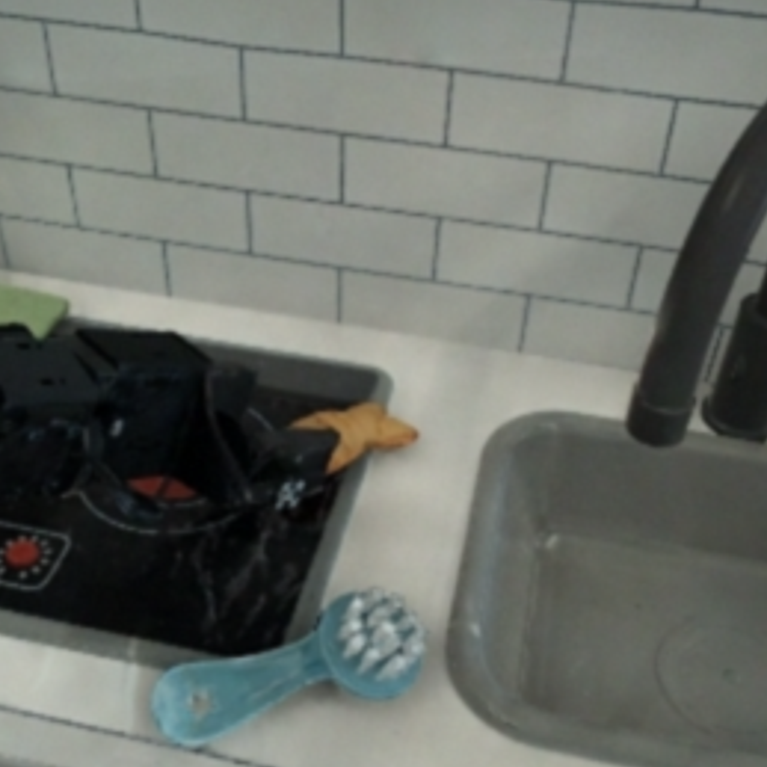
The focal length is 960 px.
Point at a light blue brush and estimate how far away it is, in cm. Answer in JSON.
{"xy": [353, 629], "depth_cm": 33.3}
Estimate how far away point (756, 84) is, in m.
0.408
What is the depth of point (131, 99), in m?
0.475
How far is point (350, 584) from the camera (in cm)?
38.7
